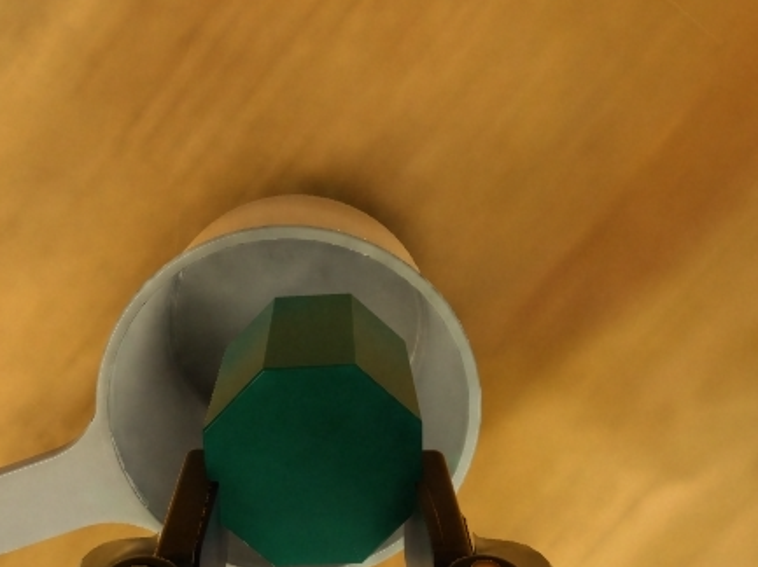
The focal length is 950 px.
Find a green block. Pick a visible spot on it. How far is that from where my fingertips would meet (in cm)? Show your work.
Where the fingertips would meet: at (316, 492), depth ≈ 18.0 cm
Green block: at (305, 364), depth ≈ 16.0 cm
Ahead = object depth − fingertip depth = 16.0 − 18.0 = -2.0 cm
Right of the fingertips ≈ -0.2 cm
Down from the fingertips ≈ -2.8 cm
Total distance = √(ahead² + right² + down²) = √((-2.0)² + (-0.2)² + (-2.8)²) = 3.4 cm
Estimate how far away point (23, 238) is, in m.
0.27
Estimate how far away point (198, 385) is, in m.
0.27
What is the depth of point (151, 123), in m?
0.26
